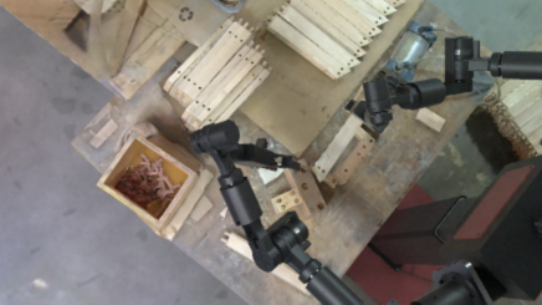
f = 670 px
the yellow wooden box @ (x=123, y=163) est. width:
0.2 m
distance from camera to the pale wooden slat @ (x=326, y=164):
1.9 m
depth at the yellow wooden box @ (x=123, y=163):
1.9 m
